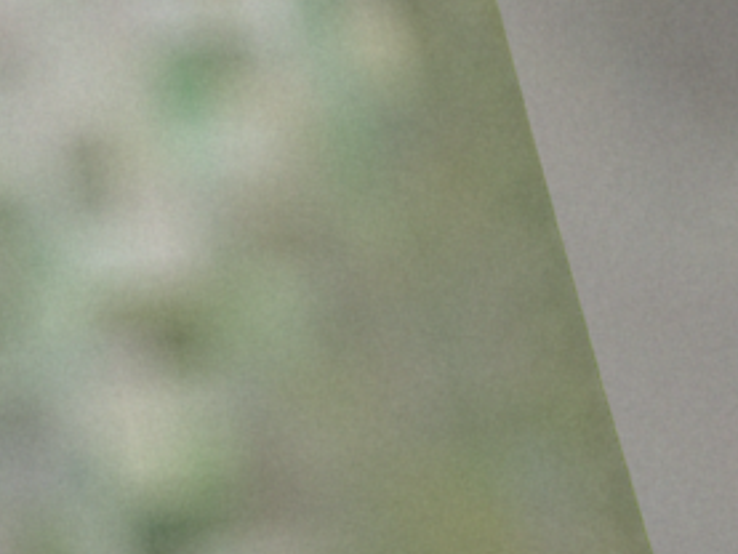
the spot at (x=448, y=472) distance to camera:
82 millimeters.
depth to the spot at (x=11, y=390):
78 millimeters.
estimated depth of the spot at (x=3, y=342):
79 millimeters.
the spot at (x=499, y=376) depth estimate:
85 millimeters.
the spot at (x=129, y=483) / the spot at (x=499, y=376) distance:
19 millimeters.
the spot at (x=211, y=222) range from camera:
85 millimeters.
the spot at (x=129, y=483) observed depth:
78 millimeters.
